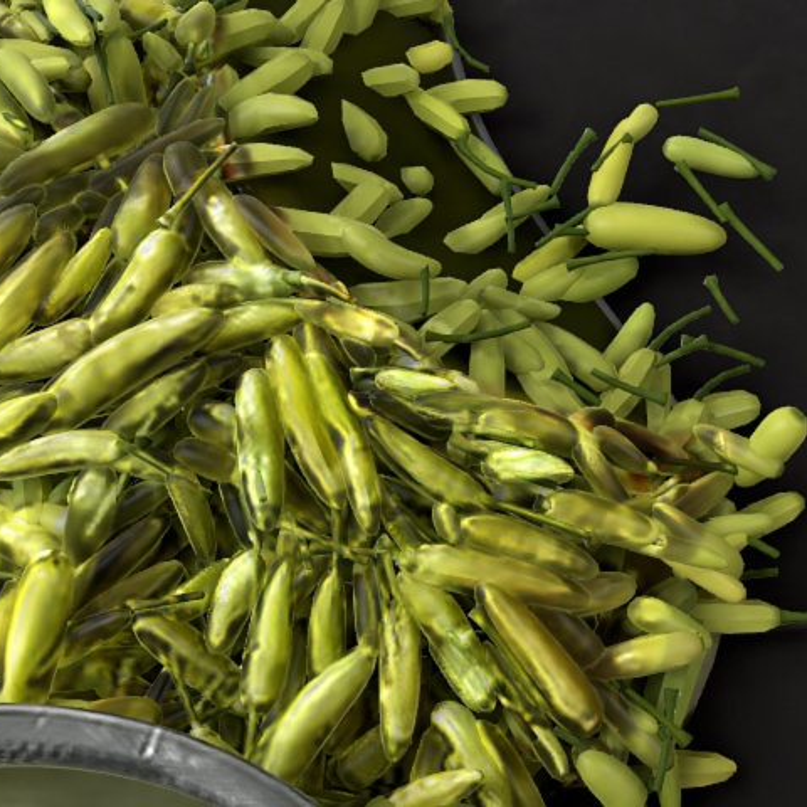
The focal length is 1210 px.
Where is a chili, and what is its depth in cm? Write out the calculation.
Position in the image: (564, 510)
Edges: (549, 494), (653, 542)
Span in pixels = √((653 − 549)² + (542 − 494)²) = 115 px
True span ≈ 3.0 cm
Depth = focal length × true span ÷ span in pixels = 1210 × 3.0 ÷ 115 = 31.6 cm
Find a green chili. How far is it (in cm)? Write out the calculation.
Position in the image: (256, 437)
Edges: (237, 449), (283, 449)
Span in pixels = 283 − 237 = 46 px
True span ≈ 1.2 cm
Depth = focal length × true span ÷ span in pixels = 1210 × 1.2 ÷ 46 = 31.6 cm
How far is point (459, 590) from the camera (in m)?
0.308
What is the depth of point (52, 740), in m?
0.254
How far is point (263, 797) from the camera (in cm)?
25.0
